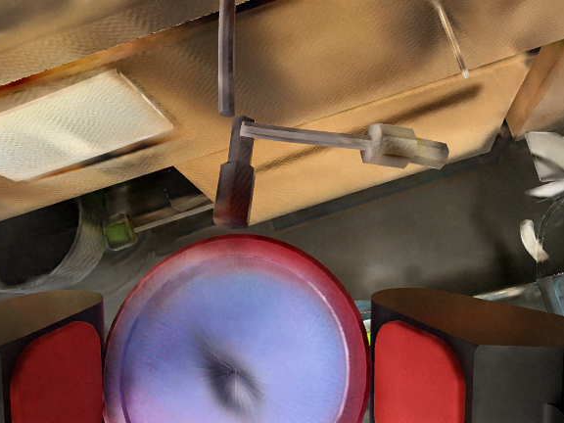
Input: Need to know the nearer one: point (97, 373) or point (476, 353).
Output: Point (476, 353)
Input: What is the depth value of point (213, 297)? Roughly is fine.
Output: Approximately 15cm
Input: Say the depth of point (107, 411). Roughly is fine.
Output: Approximately 14cm
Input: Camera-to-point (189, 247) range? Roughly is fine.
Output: Approximately 15cm
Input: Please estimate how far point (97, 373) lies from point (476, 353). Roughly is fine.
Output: Approximately 9cm
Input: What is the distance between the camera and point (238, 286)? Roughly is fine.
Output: Approximately 15cm
